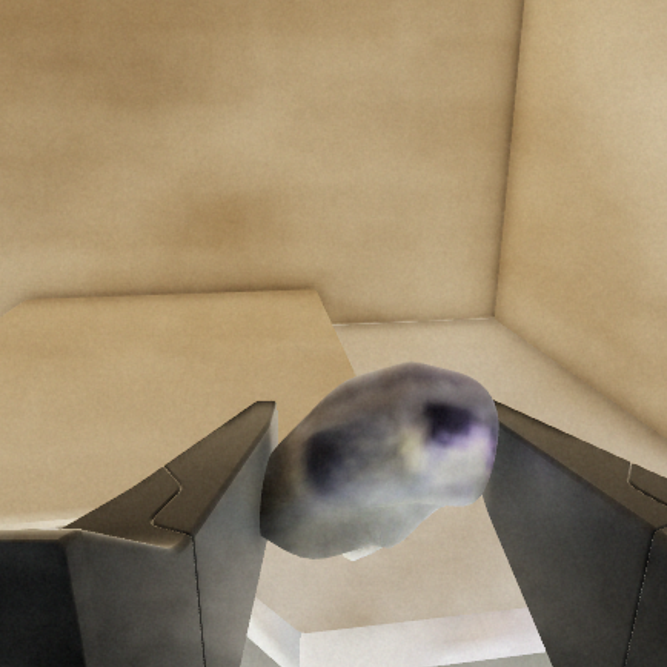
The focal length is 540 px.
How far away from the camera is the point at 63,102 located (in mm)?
319

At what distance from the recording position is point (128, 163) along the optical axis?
0.34 metres

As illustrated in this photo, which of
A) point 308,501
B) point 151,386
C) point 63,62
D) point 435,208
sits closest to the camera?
point 308,501

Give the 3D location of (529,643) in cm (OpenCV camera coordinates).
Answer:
(5.6, 8.8, 15.8)

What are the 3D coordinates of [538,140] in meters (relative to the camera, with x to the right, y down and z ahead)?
(0.128, -0.120, 0.331)

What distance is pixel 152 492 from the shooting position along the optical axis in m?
0.07

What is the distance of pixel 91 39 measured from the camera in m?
0.31

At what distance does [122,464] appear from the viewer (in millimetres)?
170

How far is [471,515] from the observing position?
19.3 cm

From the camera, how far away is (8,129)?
1.050 feet

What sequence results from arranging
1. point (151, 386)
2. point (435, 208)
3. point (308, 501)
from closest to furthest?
point (308, 501) → point (151, 386) → point (435, 208)

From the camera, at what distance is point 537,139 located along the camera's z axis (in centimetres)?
33.3

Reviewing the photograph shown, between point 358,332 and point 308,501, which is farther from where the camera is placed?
point 358,332

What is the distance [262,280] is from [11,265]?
0.16m

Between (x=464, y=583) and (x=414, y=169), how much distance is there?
0.27 metres

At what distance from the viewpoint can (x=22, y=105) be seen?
0.32 metres

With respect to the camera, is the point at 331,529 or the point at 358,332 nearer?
the point at 331,529

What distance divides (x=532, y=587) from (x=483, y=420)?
0.03 meters

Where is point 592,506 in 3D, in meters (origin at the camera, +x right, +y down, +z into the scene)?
(0.032, 0.021, 0.068)

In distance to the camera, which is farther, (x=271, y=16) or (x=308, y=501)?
(x=271, y=16)

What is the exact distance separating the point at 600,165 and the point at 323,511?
0.26 m

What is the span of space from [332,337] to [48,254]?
204 millimetres
